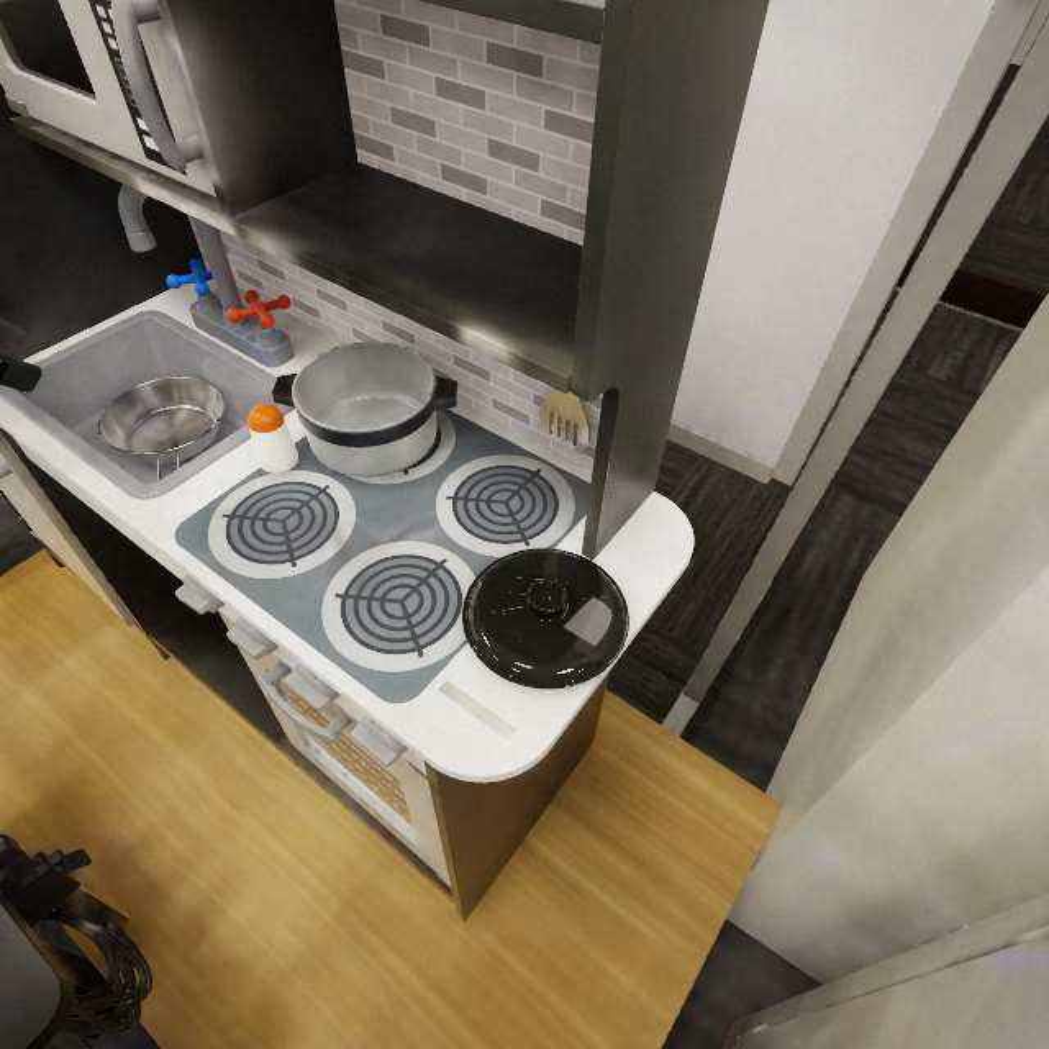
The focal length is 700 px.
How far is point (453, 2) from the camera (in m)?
0.299
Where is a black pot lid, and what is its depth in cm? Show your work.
Pixel: (540, 597)
Edge pixels: (462, 618), (628, 618)
Size in the image = 628 - 462 = 166 px
Real size ≈ 12.2 cm
Depth = focal length * real size / size in the image = 700 * 12.2 / 166 = 51.4 cm
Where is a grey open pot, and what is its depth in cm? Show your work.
Pixel: (343, 402)
Edge pixels: (311, 446), (426, 359)
Size in the image = sqrt((426 - 311)^2 + (446 - 359)^2) = 144 px
Real size ≈ 12.8 cm
Depth = focal length * real size / size in the image = 700 * 12.8 / 144 = 62.2 cm
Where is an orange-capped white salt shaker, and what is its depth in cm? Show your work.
Pixel: (269, 438)
Edge pixels: (258, 405), (283, 471)
Size in the image = sqrt((283 - 258)^2 + (471 - 405)^2) = 71 px
Real size ≈ 6.2 cm
Depth = focal length * real size / size in the image = 700 * 6.2 / 71 = 61.1 cm
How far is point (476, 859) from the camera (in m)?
0.740
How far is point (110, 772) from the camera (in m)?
0.970
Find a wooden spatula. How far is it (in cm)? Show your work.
Pixel: (567, 407)
Edge pixels: (540, 406), (591, 431)
Size in the image = sqrt((591 - 540)^2 + (431 - 406)^2) = 57 px
Real size ≈ 5.1 cm
Depth = focal length * real size / size in the image = 700 * 5.1 / 57 = 62.6 cm
